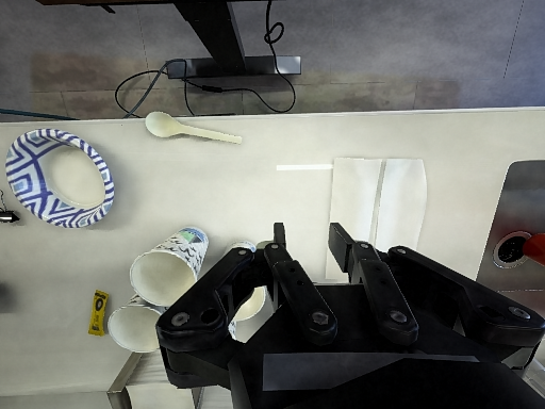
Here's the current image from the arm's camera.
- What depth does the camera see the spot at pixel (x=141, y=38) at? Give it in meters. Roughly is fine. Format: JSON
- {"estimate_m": 1.02}
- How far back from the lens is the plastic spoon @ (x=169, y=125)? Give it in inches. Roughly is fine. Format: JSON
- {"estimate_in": 13}
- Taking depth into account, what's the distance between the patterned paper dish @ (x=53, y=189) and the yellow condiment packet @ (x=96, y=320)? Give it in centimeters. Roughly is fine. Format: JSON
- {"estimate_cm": 27}
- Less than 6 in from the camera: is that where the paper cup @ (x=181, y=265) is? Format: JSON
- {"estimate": false}
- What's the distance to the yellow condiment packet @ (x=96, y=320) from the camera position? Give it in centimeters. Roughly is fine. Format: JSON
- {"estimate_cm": 43}
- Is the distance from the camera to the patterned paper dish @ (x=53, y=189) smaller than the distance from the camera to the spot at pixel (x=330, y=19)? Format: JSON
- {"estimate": true}
